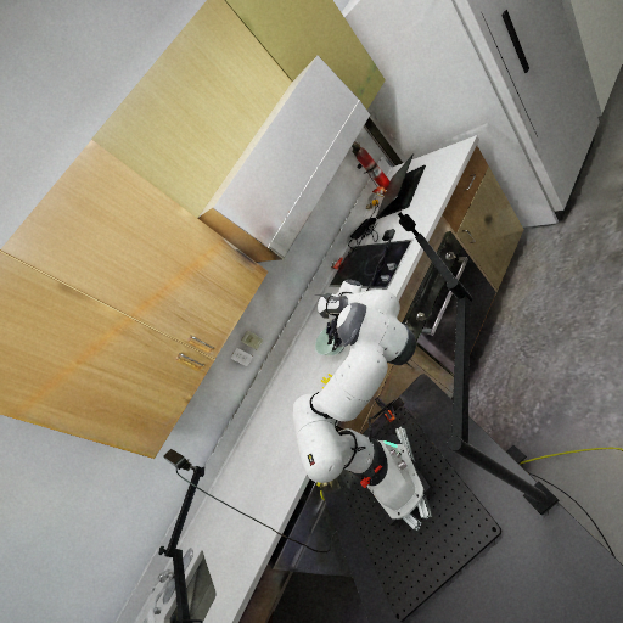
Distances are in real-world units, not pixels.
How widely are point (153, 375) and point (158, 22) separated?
1549 millimetres

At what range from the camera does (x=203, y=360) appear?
1305mm

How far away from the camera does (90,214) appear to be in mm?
1057

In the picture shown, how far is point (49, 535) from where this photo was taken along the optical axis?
137.6 centimetres

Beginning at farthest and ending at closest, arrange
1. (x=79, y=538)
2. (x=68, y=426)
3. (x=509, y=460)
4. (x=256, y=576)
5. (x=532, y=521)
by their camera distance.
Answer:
(x=79, y=538), (x=256, y=576), (x=68, y=426), (x=509, y=460), (x=532, y=521)

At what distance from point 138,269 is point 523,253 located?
229.6 cm

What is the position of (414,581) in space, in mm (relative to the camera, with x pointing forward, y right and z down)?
(853, 280, 735)

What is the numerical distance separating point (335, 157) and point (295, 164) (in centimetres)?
18.8

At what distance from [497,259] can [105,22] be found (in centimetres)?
228.5

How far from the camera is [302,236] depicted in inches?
74.60

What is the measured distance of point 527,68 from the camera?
1.562 m

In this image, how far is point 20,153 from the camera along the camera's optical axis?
3.944ft

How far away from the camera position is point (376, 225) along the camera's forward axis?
193.1cm

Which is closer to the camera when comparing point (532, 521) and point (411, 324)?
point (532, 521)

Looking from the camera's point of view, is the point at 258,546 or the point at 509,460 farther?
the point at 258,546

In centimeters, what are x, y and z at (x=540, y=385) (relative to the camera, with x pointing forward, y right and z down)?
(164.4, 120.5, 38.7)

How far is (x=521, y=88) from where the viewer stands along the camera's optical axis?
157.5 cm
